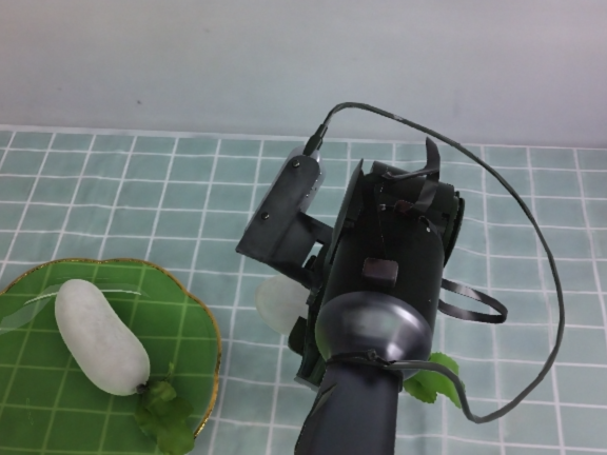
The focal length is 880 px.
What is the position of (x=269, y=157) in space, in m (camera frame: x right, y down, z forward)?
(-0.037, -0.075, 0.946)

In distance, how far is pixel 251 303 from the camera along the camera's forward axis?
0.822 m

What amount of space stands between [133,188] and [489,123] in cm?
38.4

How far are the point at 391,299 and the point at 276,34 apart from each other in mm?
525

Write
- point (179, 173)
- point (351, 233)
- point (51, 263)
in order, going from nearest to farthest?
1. point (351, 233)
2. point (51, 263)
3. point (179, 173)

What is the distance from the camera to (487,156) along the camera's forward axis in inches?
36.88

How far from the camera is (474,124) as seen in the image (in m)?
0.949

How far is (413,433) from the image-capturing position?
2.395 feet

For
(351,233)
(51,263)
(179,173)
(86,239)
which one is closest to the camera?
(351,233)

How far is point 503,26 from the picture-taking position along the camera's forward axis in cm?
85.1

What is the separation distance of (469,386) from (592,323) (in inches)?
5.19

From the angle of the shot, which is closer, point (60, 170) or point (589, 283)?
point (589, 283)

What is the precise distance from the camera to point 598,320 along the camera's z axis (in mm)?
799

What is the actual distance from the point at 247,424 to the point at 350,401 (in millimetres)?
374

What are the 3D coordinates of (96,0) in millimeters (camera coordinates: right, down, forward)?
(-206, -226, 869)

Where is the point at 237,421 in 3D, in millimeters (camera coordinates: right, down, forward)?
(-56, 164, 743)

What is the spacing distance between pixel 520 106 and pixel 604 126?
93mm

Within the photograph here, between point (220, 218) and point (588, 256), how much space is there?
0.359m

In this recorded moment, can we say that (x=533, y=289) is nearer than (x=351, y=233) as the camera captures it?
No

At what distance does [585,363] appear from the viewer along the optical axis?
771mm

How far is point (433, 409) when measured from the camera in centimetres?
74.5

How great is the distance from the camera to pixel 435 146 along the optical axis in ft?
1.419
